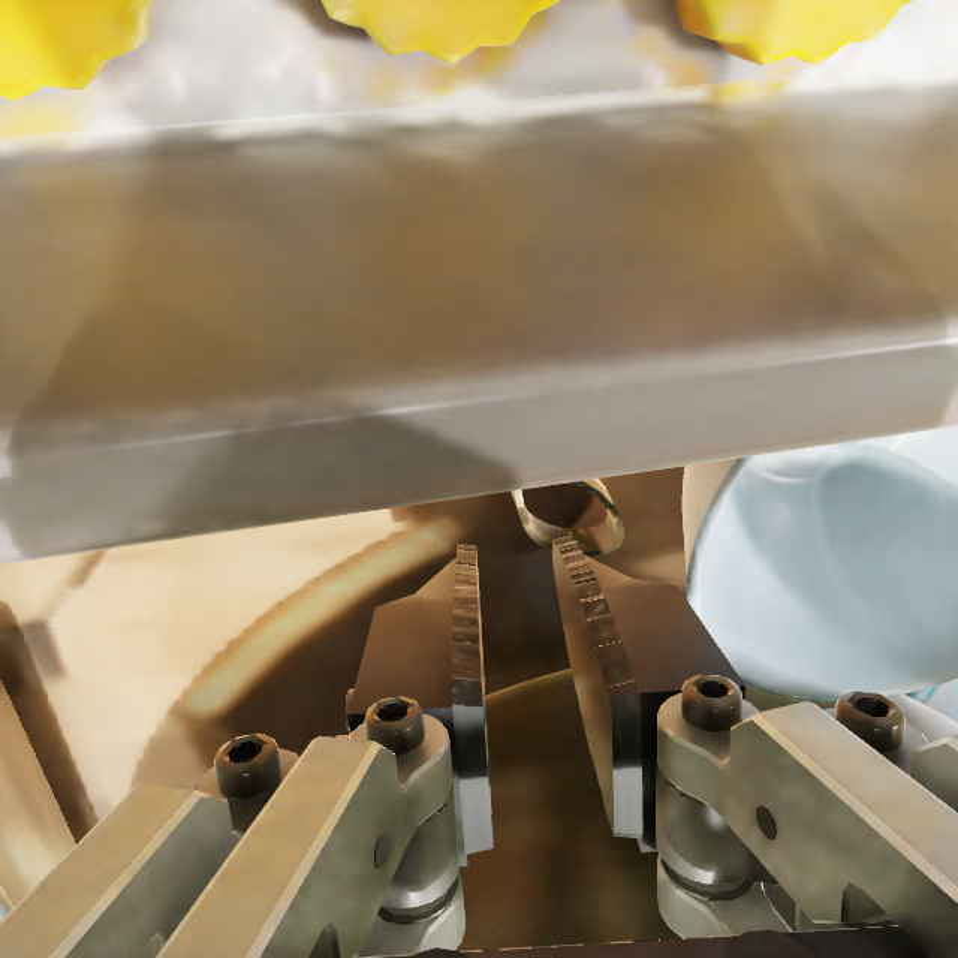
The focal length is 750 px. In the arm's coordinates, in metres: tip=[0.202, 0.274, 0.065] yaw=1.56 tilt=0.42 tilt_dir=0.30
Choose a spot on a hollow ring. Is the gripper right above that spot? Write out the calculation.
Hollow ring: pixel (612, 524)
Going straight down, the gripper lands at: (500, 524)
Offset right in the picture ≈ 0.022 m
Offset up in the picture ≈ -0.001 m
Picture right, in the arm's axes = (cos(yaw), sin(yaw)) = (cos(1.56), sin(1.56)) = (0.011, 1.000)
Picture up, in the arm's axes = (-sin(yaw), cos(yaw)) = (-1.000, 0.011)
Move = offset right × picture right + offset up × picture up = 0.022 × (0.011, 1.000) + (-0.001) × (-1.000, 0.011) = (0.001, 0.022) m
New position = tip + move = (0.202, 0.274) + (0.001, 0.022) = (0.203, 0.296) m
Length of the move = √(0.001² + 0.022²) = 0.022 m
Lined up (within 0.02 m)? 0.022 ≥ 0.02, so no
